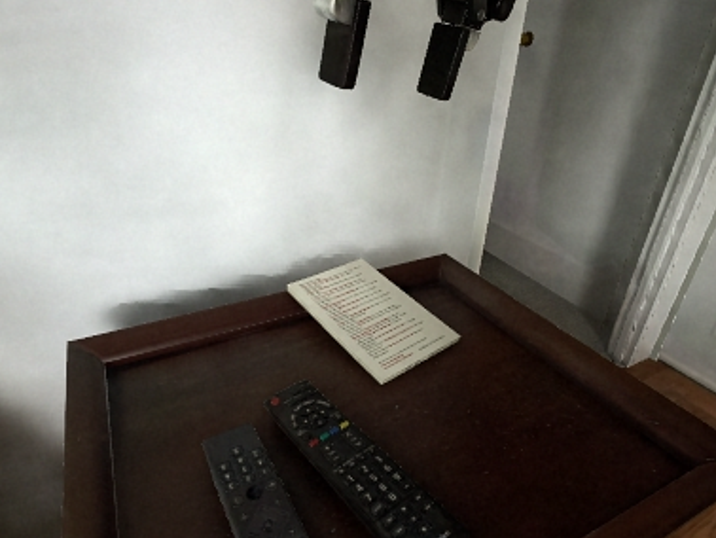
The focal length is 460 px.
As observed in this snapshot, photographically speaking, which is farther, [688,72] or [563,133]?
[563,133]

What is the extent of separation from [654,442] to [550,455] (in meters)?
0.10

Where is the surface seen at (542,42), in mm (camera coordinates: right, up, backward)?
(683, 834, -1755)

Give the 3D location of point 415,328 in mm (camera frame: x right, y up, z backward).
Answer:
(69, -72, -545)

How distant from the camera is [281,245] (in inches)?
27.20

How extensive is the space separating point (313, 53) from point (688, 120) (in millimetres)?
1146

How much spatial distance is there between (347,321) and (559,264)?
155.1cm

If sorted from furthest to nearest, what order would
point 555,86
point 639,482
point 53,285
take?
point 555,86 → point 53,285 → point 639,482

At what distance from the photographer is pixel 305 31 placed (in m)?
0.58

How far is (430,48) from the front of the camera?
26.8cm

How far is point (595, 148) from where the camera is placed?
1632mm

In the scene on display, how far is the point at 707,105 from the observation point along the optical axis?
3.905 ft

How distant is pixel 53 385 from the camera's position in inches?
23.91

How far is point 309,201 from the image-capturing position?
68.4cm

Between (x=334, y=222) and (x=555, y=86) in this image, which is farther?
(x=555, y=86)

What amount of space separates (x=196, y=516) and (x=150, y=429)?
11.0cm

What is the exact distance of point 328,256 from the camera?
2.437 feet
